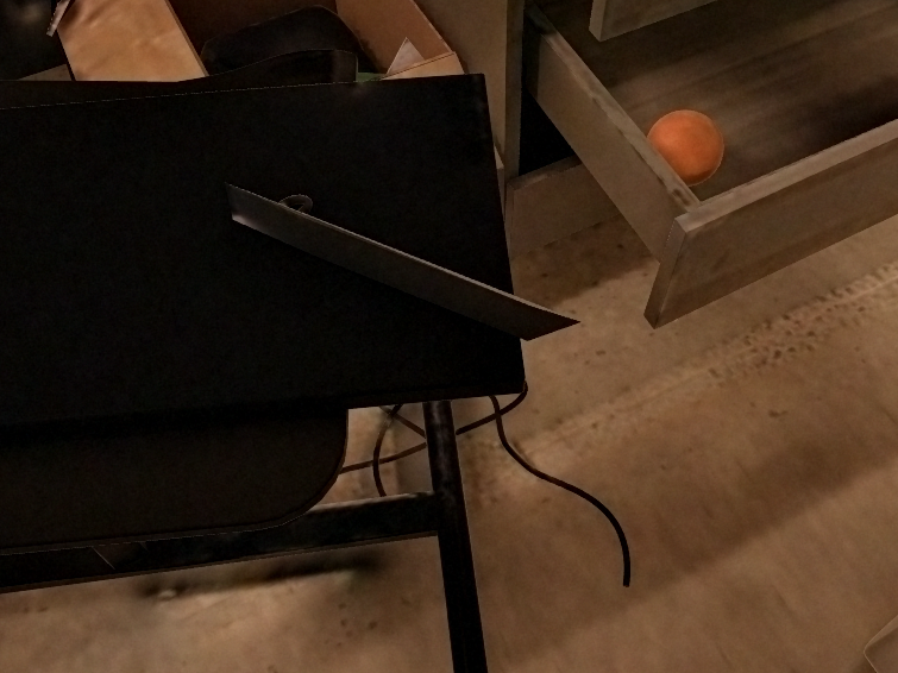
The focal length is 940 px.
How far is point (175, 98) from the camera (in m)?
0.669
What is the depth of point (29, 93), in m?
0.703
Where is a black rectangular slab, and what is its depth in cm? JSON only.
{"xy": [88, 215], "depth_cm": 60.8}
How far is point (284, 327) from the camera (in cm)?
55.7
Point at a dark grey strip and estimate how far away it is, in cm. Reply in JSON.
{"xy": [402, 271], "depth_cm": 55.4}
